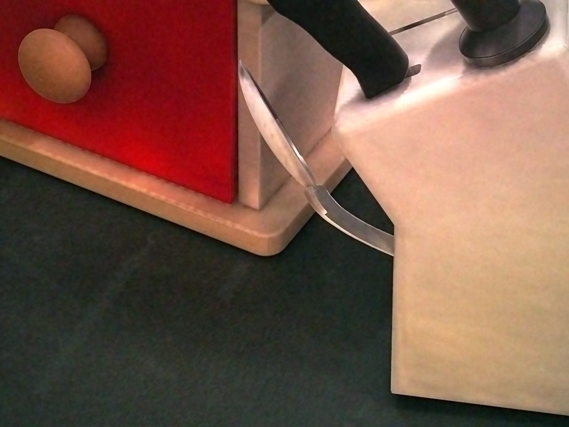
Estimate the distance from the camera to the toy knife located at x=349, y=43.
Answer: about 43.0 centimeters
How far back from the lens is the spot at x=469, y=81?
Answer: about 42.8 centimeters
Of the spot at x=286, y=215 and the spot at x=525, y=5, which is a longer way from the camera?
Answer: the spot at x=286, y=215
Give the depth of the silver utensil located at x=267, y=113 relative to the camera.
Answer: about 44.6 centimeters
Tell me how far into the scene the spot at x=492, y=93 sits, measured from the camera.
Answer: about 42.9 centimeters
